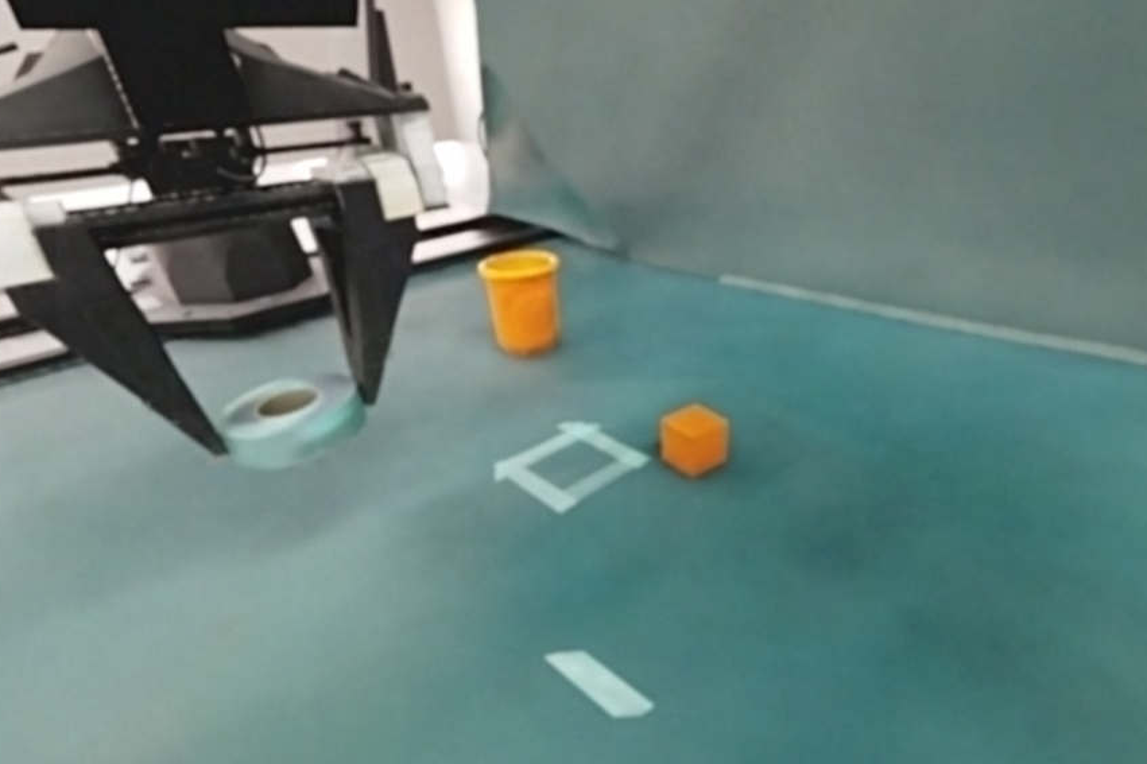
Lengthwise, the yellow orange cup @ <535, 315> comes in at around 8 centimetres.
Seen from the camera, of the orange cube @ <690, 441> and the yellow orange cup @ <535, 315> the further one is the yellow orange cup.
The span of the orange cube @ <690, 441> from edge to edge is 3 centimetres.
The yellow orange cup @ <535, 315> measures 5 centimetres across.
